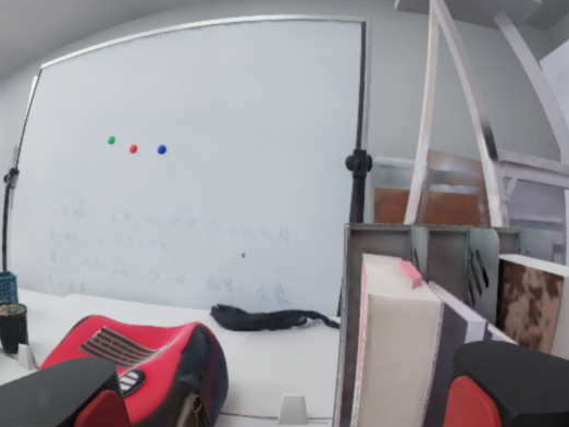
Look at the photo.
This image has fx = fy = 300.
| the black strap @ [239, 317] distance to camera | 81.4 centimeters |
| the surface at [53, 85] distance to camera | 101.9 centimeters |
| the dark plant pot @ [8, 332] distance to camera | 42.7 centimeters |
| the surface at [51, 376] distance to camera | 6.3 centimeters |
